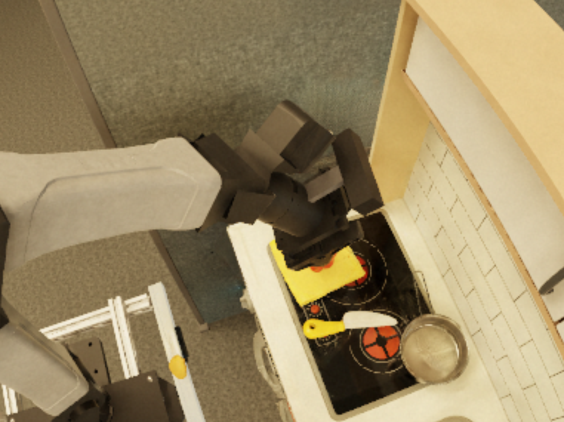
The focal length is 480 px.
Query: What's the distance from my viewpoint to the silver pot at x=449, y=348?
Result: ~24.3 inches
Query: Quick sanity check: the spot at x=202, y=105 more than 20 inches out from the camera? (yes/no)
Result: yes
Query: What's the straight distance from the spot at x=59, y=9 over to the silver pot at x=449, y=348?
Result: ~26.5 inches
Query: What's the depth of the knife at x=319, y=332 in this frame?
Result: ~24.6 inches
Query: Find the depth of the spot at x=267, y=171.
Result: ~17.3 inches
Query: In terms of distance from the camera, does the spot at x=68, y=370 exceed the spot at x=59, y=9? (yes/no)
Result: no
